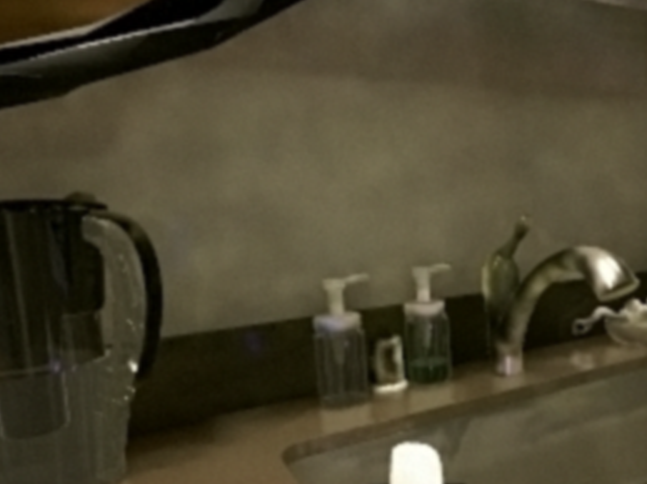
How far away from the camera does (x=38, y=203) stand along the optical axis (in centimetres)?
48.1

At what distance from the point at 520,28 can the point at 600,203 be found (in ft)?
1.097

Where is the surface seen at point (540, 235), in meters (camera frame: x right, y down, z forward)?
(0.377, -0.011, 0.859)

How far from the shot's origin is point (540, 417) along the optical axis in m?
0.666

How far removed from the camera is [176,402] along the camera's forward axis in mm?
668

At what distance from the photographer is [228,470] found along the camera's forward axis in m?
0.511

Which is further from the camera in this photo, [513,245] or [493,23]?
[493,23]

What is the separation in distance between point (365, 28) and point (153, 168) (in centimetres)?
34.8

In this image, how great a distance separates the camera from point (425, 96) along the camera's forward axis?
2.602 ft

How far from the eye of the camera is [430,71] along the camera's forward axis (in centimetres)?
79.6

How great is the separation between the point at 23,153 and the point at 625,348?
0.865 metres

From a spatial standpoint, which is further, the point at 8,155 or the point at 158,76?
the point at 158,76

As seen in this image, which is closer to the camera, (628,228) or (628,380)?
(628,380)

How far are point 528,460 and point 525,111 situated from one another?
55.2 cm

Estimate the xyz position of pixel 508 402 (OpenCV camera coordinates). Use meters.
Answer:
(0.245, 0.212, 0.646)

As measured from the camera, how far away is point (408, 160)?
783 millimetres

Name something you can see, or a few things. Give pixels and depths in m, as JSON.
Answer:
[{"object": "bowl", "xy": [640, 330], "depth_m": 0.759}, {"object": "pitcher", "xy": [6, 315], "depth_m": 0.474}, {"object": "soap dispenser", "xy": [343, 340], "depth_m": 0.647}]

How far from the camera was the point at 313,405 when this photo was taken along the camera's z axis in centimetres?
67.7
